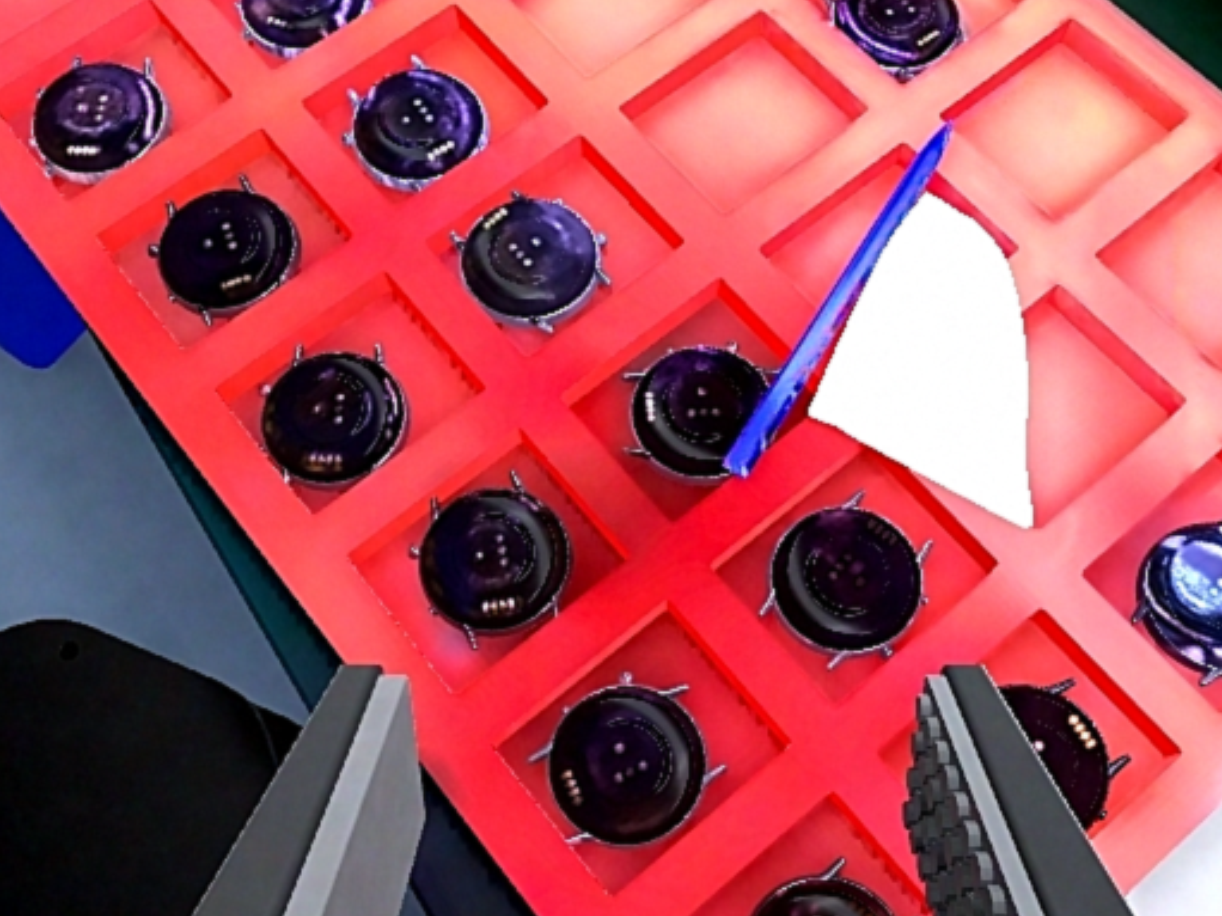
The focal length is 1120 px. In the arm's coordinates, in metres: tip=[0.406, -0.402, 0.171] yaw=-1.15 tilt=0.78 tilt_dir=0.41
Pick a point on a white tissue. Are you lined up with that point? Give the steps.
White tissue: pixel (948, 355)
Where the gripper would land if lowered straight down: (655, 830)
Error right in the image ~ 0.085 m
Error up in the image ~ 0.134 m
Image right, in the arm's axes = (cos(yaw), sin(yaw)) = (cos(-1.15), sin(-1.15)) = (0.408, -0.913)
Image up, in the arm's axes = (-sin(yaw), cos(yaw)) = (0.913, 0.408)
Move = error right * image right + error up * image up = 0.085 * (0.408, -0.913) + 0.134 * (0.913, 0.408) = (0.157, -0.023) m
Goal = tip + move = (0.406, -0.402) + (0.157, -0.023) = (0.563, -0.425) m
Distance to move = sqrt(0.157**2 + (-0.023)**2) = 0.159 m
Lined up (within 0.02 m)? 0.159 >= 0.02, so no
